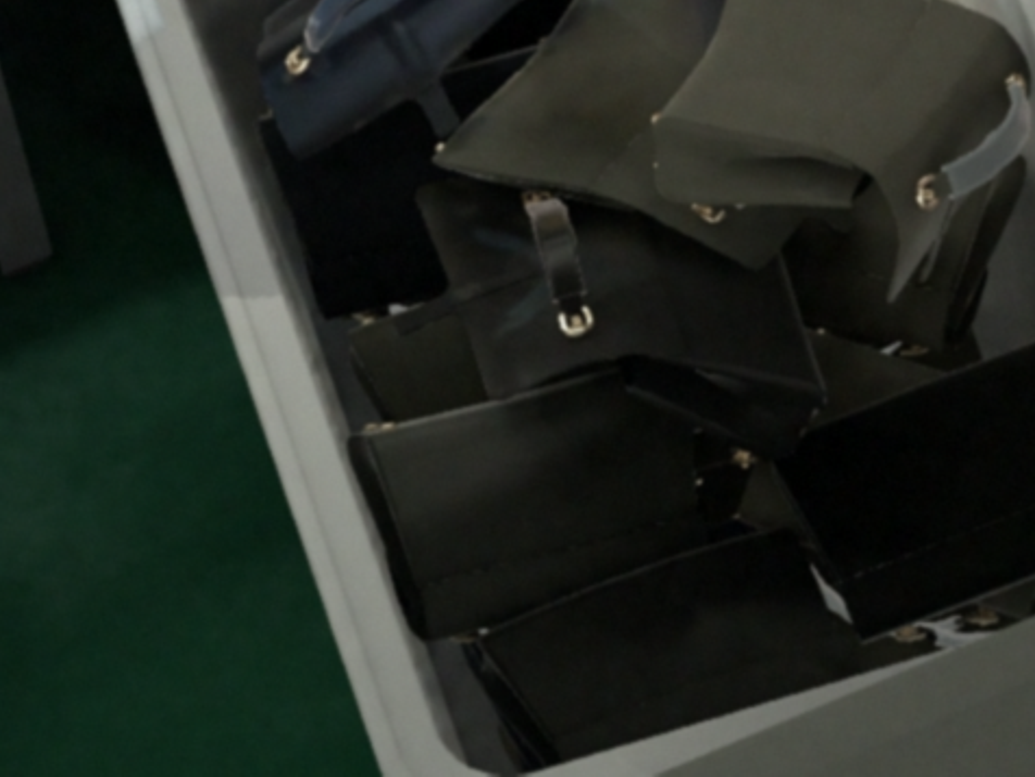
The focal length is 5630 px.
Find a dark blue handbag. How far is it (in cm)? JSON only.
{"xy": [325, 42], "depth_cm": 407.1}
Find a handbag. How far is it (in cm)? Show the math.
Position in the image: (686, 336)
Endpoints: (447, 279), (815, 359)
Size in pixels = √((815 − 447)² + (359 − 279)²) = 377 px
Physical size ≈ 26.7 cm
Depth = focal length × physical size ÷ size in pixels = 5630 × 26.7 ÷ 377 = 398.7 cm
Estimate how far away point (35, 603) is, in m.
4.481
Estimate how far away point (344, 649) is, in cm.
378.0
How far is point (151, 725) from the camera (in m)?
4.418
